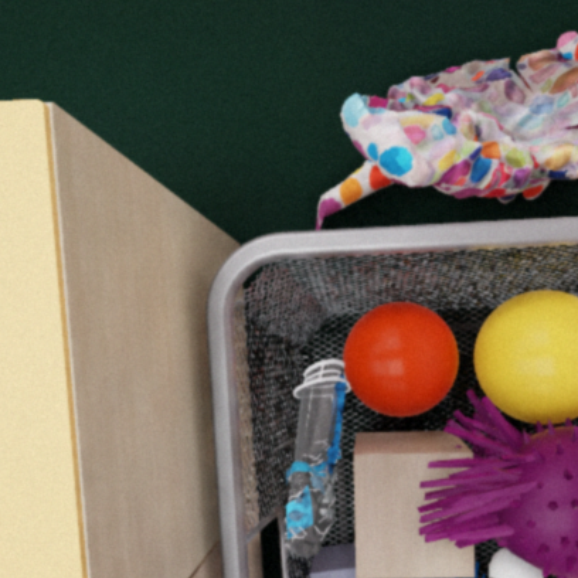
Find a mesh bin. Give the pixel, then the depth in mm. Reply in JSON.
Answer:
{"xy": [221, 427], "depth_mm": 176}

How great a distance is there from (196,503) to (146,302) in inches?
2.87

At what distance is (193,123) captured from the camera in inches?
10.85

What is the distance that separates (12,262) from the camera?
0.114 metres

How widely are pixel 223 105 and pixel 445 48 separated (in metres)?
0.116

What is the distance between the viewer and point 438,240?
0.171 metres

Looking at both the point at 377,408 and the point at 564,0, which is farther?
the point at 564,0

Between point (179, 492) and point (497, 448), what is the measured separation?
0.122 metres

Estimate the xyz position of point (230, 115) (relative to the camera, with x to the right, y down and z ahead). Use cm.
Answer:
(-2.7, -8.5, 27.3)

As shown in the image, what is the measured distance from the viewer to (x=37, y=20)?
0.295 m

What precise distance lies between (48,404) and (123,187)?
0.063 meters

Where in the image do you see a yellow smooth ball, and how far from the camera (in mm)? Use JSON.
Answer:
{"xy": [554, 350], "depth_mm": 174}

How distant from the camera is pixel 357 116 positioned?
0.579 feet

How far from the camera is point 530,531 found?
155mm

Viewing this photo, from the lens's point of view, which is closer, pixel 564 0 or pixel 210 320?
pixel 210 320

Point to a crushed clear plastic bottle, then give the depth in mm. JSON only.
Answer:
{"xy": [312, 437], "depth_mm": 199}

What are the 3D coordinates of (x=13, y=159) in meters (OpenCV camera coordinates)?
(-0.055, -0.025, 0.116)

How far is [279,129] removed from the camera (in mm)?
268

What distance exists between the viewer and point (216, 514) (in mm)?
186

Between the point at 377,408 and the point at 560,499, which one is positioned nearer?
the point at 560,499
